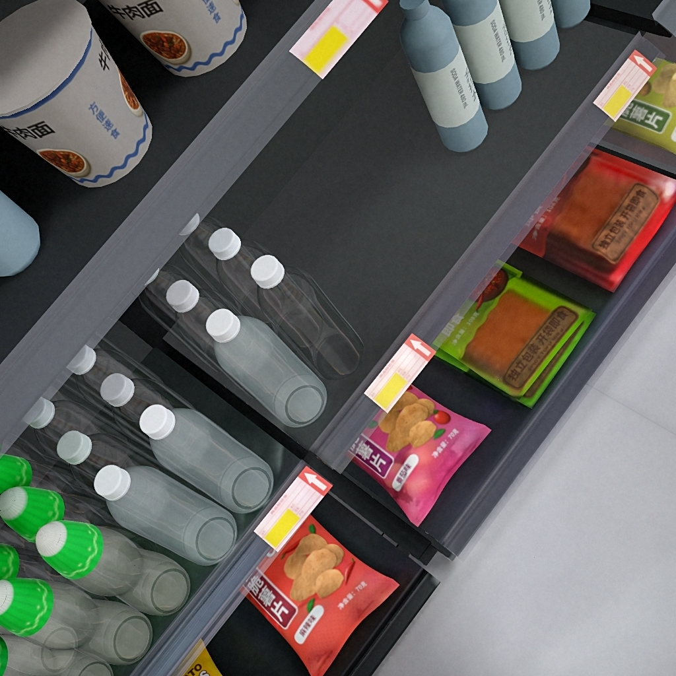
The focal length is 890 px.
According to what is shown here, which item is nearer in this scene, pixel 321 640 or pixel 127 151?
pixel 127 151

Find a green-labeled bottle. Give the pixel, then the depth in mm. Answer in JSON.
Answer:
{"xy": [106, 573], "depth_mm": 885}

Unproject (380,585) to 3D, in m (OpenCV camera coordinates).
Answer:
(0.060, 0.351, 1.258)

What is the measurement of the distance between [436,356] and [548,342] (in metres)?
0.18

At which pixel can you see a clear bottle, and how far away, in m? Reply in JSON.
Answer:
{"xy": [214, 476], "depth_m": 0.943}

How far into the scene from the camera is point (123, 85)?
74.2cm

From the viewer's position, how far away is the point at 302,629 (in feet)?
4.09

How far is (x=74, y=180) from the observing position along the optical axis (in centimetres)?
78.5

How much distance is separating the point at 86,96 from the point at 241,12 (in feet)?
0.60

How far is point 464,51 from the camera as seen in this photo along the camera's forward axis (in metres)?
1.09

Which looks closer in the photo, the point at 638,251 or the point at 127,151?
the point at 127,151

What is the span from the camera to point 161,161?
0.77m

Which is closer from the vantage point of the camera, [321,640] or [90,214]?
[90,214]

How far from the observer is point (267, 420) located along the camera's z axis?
1127 mm

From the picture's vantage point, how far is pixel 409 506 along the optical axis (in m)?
1.29

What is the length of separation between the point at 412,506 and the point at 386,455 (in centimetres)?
8.2

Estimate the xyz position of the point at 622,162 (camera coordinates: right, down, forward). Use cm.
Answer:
(45.6, -28.2, 142.2)

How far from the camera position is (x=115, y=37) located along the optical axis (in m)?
0.87

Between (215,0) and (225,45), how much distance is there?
4.4 centimetres
